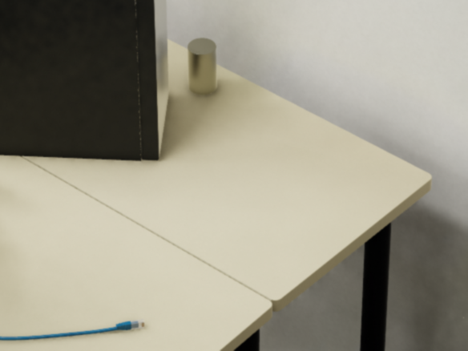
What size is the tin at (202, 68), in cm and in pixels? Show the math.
Actual size: about 10.0 cm
Edges: (202, 37), (202, 95)
Apparent size = 95 - 37 = 58 px
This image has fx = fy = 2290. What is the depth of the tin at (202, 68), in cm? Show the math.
Distance from the camera = focal length * actual size / apparent size = 2290 * 10.0 / 58 = 394.8 cm
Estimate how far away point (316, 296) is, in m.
4.316
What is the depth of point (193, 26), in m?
4.171
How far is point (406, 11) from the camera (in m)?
3.763
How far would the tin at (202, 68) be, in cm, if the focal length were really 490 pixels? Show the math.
Distance from the camera = focal length * actual size / apparent size = 490 * 10.0 / 58 = 84.5 cm
